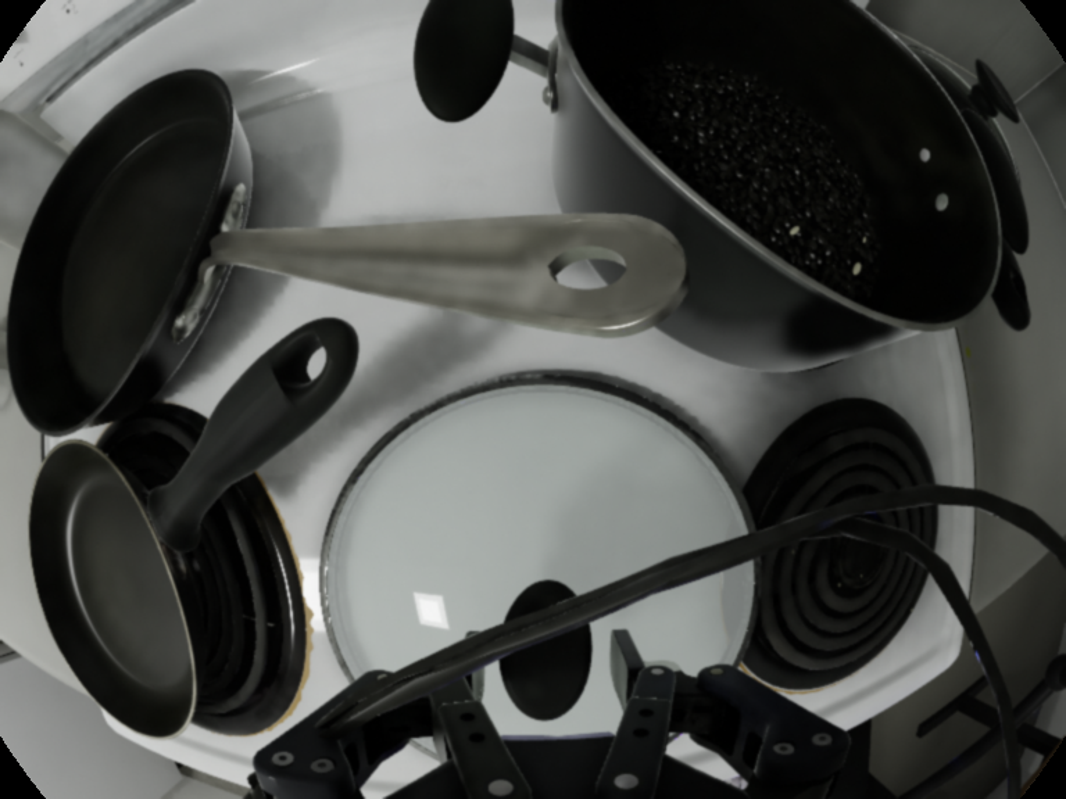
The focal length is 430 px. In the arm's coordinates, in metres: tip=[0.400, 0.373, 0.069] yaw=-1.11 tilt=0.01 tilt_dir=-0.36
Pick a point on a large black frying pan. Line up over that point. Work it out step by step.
Large black frying pan: at (111, 275)
Spot straight below the gripper: (546, 640)
Gap right in the image ≈ -0.320 m
Gap up in the image ≈ 0.200 m
Image right, in the arm's axes = (cos(yaw), sin(yaw)) = (cos(-1.11), sin(-1.11)) = (0.445, -0.896)
Image up, in the arm's axes = (-sin(yaw), cos(yaw)) = (0.896, 0.445)
Move = gap right × image right + gap up × image up = -0.320 × (0.445, -0.896) + 0.200 × (0.896, 0.445) = (0.037, 0.376) m
Target = tip + move = (0.400, 0.373) + (0.037, 0.376) = (0.437, 0.749) m
Distance to move = √(0.037² + 0.376²) = 0.378 m
Lined up already (within 0.02 m)? 0.378 ≥ 0.02, so no
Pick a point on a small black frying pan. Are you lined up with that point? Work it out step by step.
Small black frying pan: at (118, 602)
Spot straight below the gripper: (546, 640)
Gap right in the image ≈ -0.297 m
Gap up in the image ≈ -0.037 m, after correcting for the viewing angle (in raw pixels, the point is above the landing spot)
Image right, in the arm's axes = (cos(yaw), sin(yaw)) = (cos(-1.11), sin(-1.11)) = (0.445, -0.896)
Image up, in the arm's axes = (-sin(yaw), cos(yaw)) = (0.896, 0.445)
Move = gap right × image right + gap up × image up = -0.297 × (0.445, -0.896) + (-0.037) × (0.896, 0.445) = (-0.165, 0.250) m
Target = tip + move = (0.400, 0.373) + (-0.165, 0.250) = (0.235, 0.623) m
Distance to move = √((-0.165)² + 0.250²) = 0.300 m
Lined up (within 0.02 m)? 0.300 ≥ 0.02, so no
